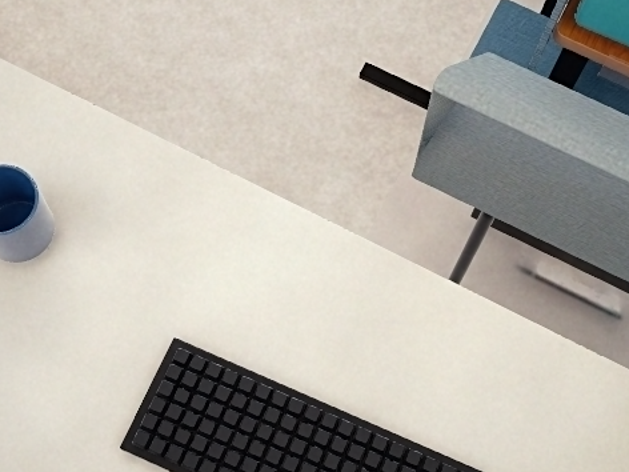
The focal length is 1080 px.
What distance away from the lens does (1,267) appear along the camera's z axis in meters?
1.20

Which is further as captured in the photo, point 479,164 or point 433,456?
point 479,164

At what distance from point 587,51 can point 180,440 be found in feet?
2.29

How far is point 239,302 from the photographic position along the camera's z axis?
46.94 inches

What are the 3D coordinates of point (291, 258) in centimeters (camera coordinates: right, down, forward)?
(-2.6, 2.5, 121.2)

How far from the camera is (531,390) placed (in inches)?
46.02

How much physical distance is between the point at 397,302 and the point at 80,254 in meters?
0.36

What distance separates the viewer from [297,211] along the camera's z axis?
123.1cm

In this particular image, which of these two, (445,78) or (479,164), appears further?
(479,164)

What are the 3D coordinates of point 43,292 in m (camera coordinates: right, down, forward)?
(-0.299, 0.062, 1.189)

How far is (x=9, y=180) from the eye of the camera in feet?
3.84

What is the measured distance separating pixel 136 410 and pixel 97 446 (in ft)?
0.18

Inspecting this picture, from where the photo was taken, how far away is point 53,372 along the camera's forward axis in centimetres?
115.9

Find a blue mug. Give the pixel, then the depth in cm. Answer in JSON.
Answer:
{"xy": [15, 230], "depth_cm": 111.2}

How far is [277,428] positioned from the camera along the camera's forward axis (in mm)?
1134

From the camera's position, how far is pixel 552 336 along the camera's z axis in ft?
3.90

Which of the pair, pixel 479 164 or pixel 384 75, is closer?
pixel 479 164

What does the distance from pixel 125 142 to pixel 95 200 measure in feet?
0.26
